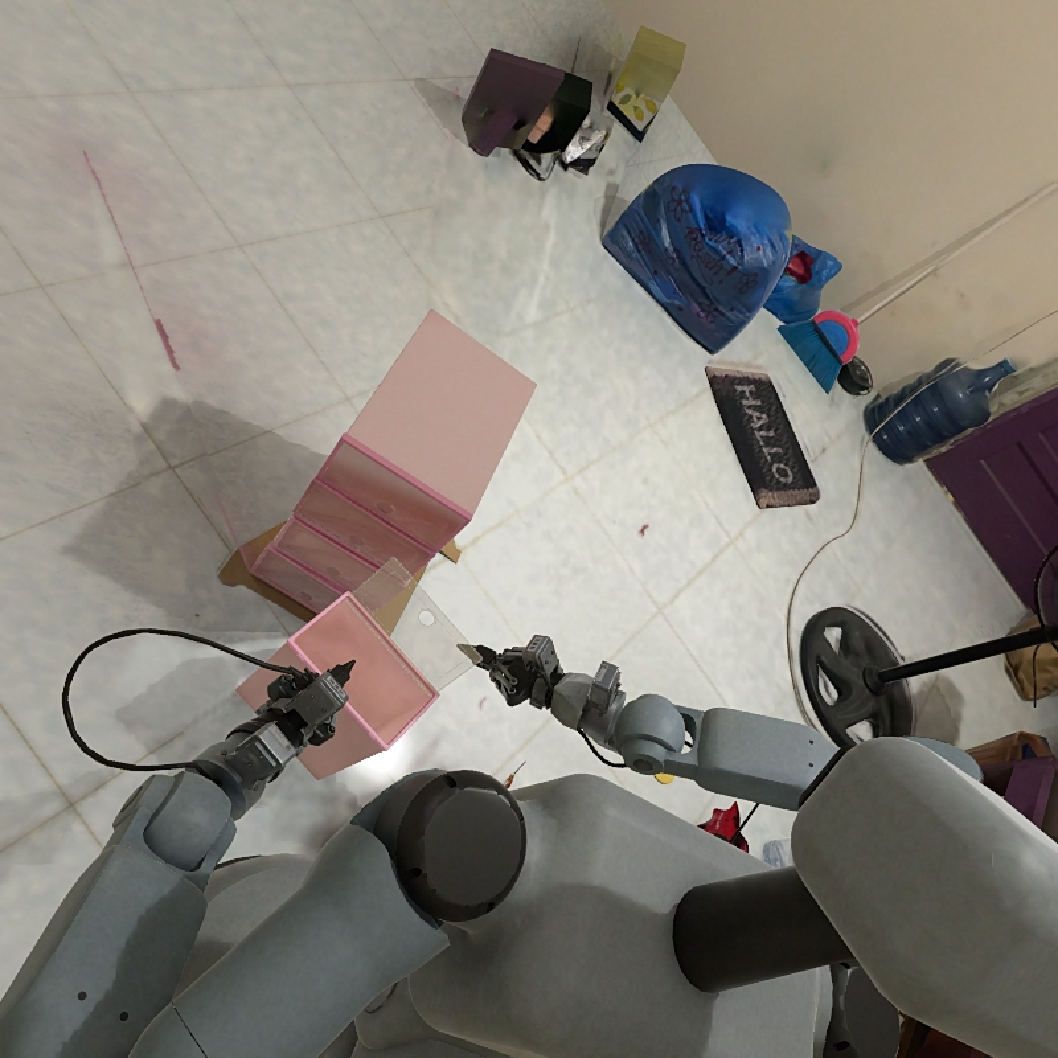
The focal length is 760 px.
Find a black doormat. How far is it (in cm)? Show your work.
Location: (737, 400)
Edges: (733, 370), (792, 506)
Size in pixels = sqrt((792 - 733)^2 + (506 - 370)^2) = 148 px
True size ≈ 48.0 cm
Depth = focal length * true size / size in pixels = 760 * 48.0 / 148 = 246.5 cm
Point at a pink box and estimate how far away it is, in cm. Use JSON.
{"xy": [401, 455], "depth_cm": 102.5}
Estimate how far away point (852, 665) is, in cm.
210.9
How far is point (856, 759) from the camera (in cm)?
47.5
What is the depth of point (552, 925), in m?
0.537
